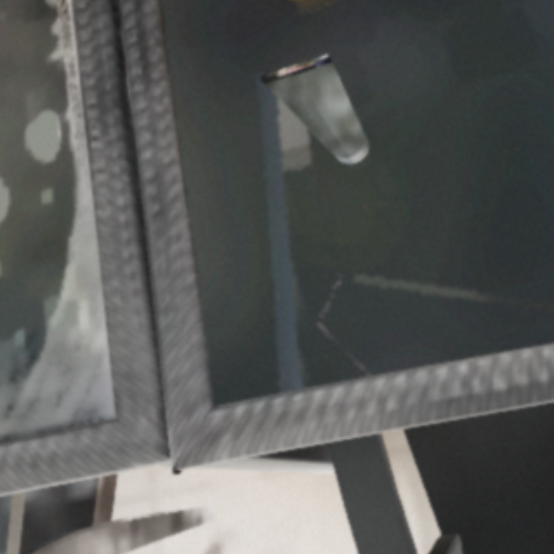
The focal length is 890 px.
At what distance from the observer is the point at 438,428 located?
3.377ft

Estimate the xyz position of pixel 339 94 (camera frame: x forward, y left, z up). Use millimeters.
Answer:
(678, -48, 139)

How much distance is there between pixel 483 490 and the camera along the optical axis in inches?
39.12

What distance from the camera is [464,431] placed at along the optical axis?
1018mm

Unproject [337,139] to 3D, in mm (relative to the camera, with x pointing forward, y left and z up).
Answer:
(731, -51, 113)

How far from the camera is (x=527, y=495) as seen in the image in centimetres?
97.7

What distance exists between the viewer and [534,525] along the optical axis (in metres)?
0.967

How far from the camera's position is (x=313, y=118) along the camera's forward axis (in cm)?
69.7

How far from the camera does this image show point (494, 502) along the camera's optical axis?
986 millimetres

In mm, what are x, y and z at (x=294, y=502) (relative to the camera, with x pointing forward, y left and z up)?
(1450, -30, -371)

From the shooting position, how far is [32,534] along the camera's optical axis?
1150mm

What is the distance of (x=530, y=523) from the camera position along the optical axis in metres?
0.968
